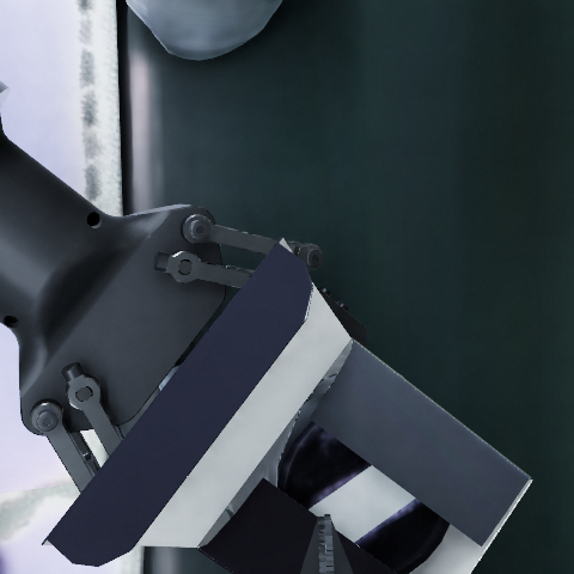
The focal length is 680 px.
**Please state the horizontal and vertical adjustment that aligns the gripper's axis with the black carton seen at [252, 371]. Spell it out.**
Left thirteen millimetres; up fifteen millimetres

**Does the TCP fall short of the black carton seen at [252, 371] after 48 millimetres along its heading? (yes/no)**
No

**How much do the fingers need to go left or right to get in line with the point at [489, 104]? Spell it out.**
Right ninety-seven millimetres

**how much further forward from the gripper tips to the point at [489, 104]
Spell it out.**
Two hundred eighty-eight millimetres

